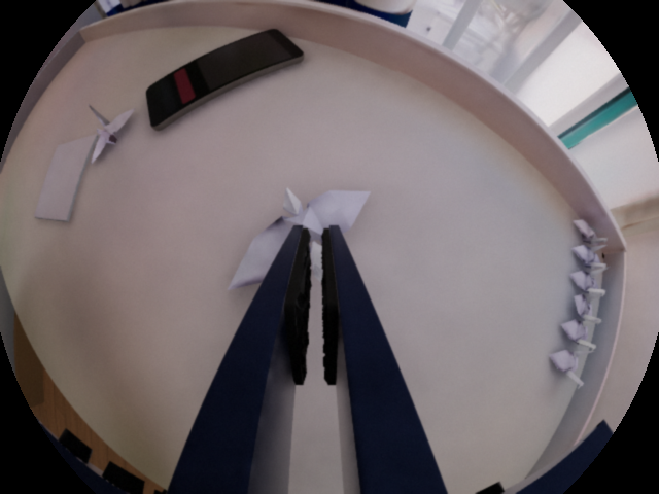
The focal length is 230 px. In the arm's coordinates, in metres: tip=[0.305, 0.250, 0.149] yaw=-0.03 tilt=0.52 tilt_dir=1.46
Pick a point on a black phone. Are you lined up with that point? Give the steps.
Black phone: at (184, 82)
Where the gripper would land: (314, 267)
Offset right in the image ≈ -0.124 m
Offset up in the image ≈ 0.166 m
Image right, in the arm's axes = (cos(yaw), sin(yaw)) = (cos(-0.03), sin(-0.03)) = (1.000, -0.030)
Image up, in the arm's axes = (-sin(yaw), cos(yaw)) = (0.030, 1.000)
Move = offset right × image right + offset up × image up = -0.124 × (1.000, -0.030) + 0.166 × (0.030, 1.000) = (-0.119, 0.170) m
Target = tip + move = (0.305, 0.250) + (-0.119, 0.170) = (0.186, 0.420) m
Length of the move = √((-0.119)² + 0.170²) = 0.208 m
Lined up (within 0.02 m)? 0.208 ≥ 0.02, so no
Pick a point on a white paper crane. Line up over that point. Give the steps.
White paper crane: at (111, 127)
Where the gripper would land: (314, 267)
Offset right in the image ≈ -0.198 m
Offset up in the image ≈ 0.126 m
Image right, in the arm's axes = (cos(yaw), sin(yaw)) = (cos(-0.03), sin(-0.03)) = (1.000, -0.030)
Image up, in the arm's axes = (-sin(yaw), cos(yaw)) = (0.030, 1.000)
Move = offset right × image right + offset up × image up = -0.198 × (1.000, -0.030) + 0.126 × (0.030, 1.000) = (-0.194, 0.132) m
Target = tip + move = (0.305, 0.250) + (-0.194, 0.132) = (0.111, 0.382) m
Length of the move = √((-0.194)² + 0.132²) = 0.235 m
Lined up before moving (within 0.02 m)? 0.235 ≥ 0.02, so no
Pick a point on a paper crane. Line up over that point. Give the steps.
Paper crane: at (590, 255)
Where the gripper would land: (314, 267)
Offset right in the image ≈ 0.332 m
Offset up in the image ≈ -0.001 m
Image right, in the arm's axes = (cos(yaw), sin(yaw)) = (cos(-0.03), sin(-0.03)) = (1.000, -0.030)
Image up, in the arm's axes = (-sin(yaw), cos(yaw)) = (0.030, 1.000)
Move = offset right × image right + offset up × image up = 0.332 × (1.000, -0.030) + (-0.001) × (0.030, 1.000) = (0.332, -0.011) m
Target = tip + move = (0.305, 0.250) + (0.332, -0.011) = (0.637, 0.239) m
Length of the move = √(0.332² + (-0.011)²) = 0.332 m
Lined up before moving (within 0.02 m)? 0.332 ≥ 0.02, so no
